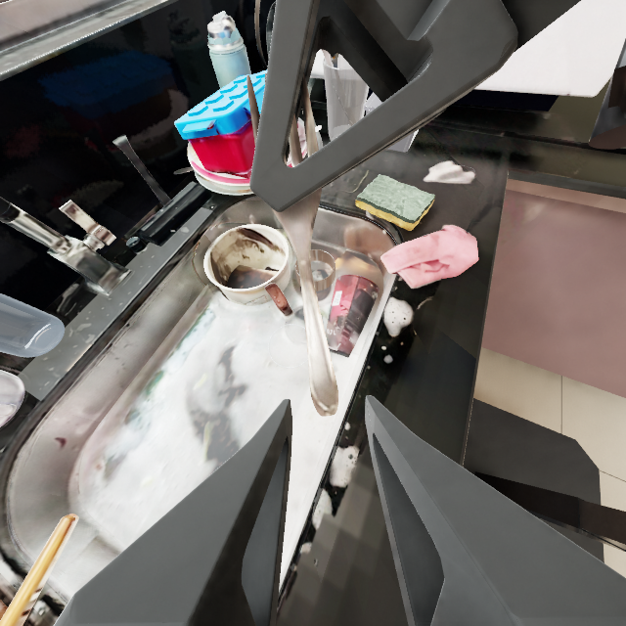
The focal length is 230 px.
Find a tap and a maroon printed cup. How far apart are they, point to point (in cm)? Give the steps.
Tap: at (95, 264), depth ≈ 33.2 cm
Maroon printed cup: at (348, 297), depth ≈ 41.5 cm
Difference across the image ≈ 37.4 cm
Depth difference = 41.5 - 33.2 = 8.3 cm
Total distance = √(difference across the image² + depth difference²) = √(37.4² + 8.3²) = 38.3 cm
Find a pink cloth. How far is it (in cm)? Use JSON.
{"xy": [461, 247], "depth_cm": 35.1}
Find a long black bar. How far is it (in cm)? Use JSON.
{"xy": [193, 197], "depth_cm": 42.3}
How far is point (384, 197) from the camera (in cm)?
38.6
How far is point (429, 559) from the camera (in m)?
0.068
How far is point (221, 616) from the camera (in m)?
0.037
